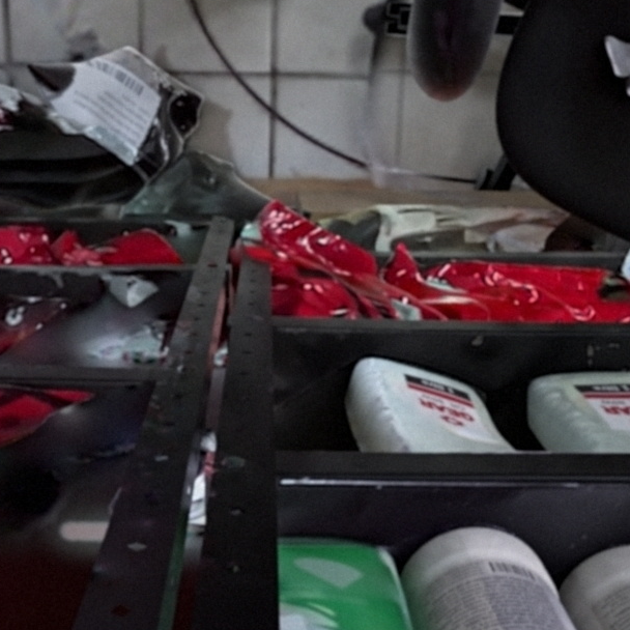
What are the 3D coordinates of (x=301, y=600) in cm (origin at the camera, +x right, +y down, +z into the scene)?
(-0.7, 12.8, 41.0)

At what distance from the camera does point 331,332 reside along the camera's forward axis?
758mm

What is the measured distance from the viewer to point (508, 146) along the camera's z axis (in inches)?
42.72

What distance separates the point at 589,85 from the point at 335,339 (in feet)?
1.635

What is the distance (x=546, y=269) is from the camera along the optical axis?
110.0 centimetres

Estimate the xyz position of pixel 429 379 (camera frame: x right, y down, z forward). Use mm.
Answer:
(91, 52, 742)

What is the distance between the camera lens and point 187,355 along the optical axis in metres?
0.690

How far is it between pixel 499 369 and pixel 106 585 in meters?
0.471

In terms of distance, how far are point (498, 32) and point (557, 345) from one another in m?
0.796

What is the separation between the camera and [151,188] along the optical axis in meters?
1.482

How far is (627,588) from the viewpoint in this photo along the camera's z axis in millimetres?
441

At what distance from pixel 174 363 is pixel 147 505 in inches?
9.21

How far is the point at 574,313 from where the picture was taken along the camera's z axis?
104.9 cm

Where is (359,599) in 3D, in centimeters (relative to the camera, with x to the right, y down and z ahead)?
(1.9, 12.8, 41.2)

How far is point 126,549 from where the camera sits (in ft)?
1.318

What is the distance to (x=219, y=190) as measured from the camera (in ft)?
4.785

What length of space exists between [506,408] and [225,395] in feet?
1.002
